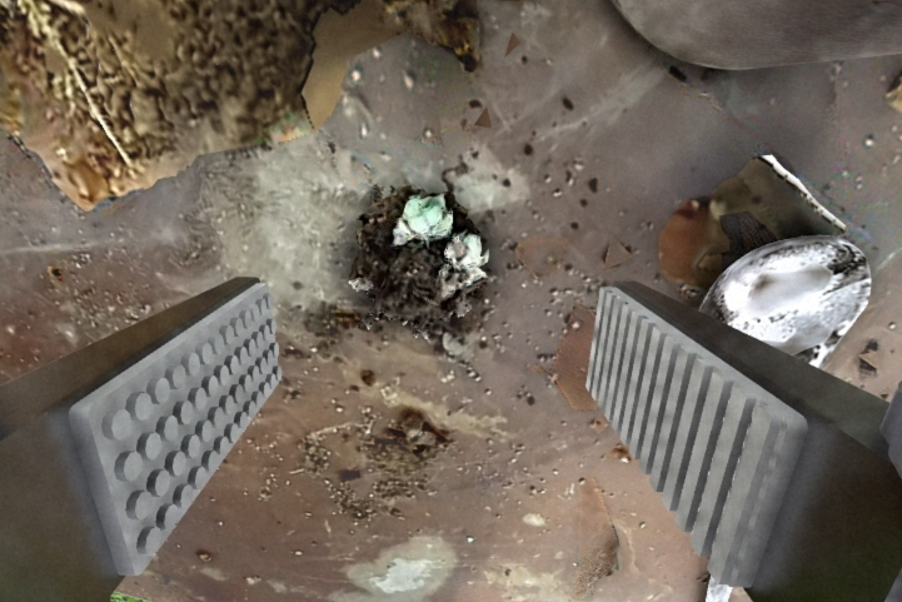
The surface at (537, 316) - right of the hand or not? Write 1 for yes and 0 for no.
1
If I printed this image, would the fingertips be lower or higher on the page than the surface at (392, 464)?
The fingertips are higher in the image.
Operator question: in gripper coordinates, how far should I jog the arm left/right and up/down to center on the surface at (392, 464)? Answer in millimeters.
The alignment correction needed for the surface at (392, 464) in the end effector's frame is 19 millimeters left and 94 millimeters down.
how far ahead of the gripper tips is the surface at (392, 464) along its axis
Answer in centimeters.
8.5 centimeters or so.
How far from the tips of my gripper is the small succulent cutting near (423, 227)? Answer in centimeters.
Estimated at 6.6 centimeters.
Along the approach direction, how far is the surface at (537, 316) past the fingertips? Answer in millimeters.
83 millimeters more.
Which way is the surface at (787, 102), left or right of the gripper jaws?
I'm going with right.
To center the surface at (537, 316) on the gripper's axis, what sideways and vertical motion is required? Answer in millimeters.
To line the gripper up with the surface at (537, 316) in its own frame, it should move 40 millimeters right and 22 millimeters down.
